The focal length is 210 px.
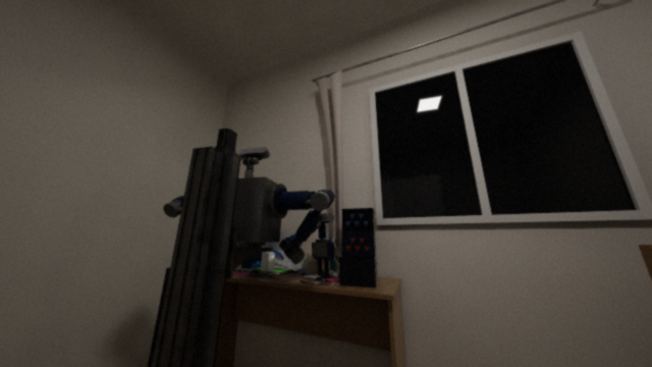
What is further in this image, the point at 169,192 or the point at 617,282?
the point at 169,192

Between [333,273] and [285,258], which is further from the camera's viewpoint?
[285,258]

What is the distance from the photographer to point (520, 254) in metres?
1.009

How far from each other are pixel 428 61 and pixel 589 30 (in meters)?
0.779

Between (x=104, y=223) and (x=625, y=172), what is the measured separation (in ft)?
9.029

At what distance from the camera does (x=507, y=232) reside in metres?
1.047

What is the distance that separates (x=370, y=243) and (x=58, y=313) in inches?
66.56

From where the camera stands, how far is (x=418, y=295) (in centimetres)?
113.4

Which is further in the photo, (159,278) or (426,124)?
(159,278)

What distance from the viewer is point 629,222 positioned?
89.5 centimetres

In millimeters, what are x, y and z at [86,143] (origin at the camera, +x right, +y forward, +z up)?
(-1453, 1257, 244)

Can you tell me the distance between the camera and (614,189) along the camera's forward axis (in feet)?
3.053

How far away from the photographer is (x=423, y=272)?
1.150 meters

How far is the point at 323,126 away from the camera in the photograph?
1666 millimetres

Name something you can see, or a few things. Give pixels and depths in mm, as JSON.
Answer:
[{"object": "beige curtain", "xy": [338, 113], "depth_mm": 1490}, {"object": "black box", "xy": [343, 269], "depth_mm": 990}]

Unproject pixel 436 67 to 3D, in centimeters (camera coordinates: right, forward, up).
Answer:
(75.1, 141.0, 78.6)

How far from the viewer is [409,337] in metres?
1.103

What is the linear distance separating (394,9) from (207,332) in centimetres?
219.8
